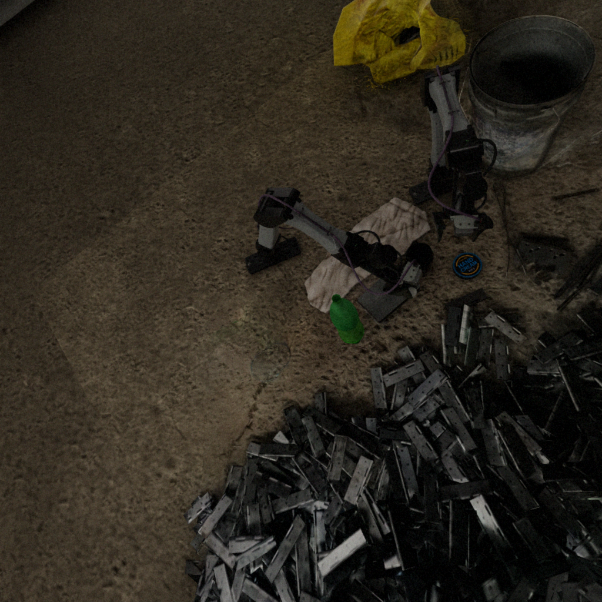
Euclidean the hinge at (572, 353)–the drilled metal bracket at (555, 266): 0.28m
the hinge at (572, 353) depth (from camera): 1.23m
the grey bucket at (529, 57) distance to camera: 1.38m
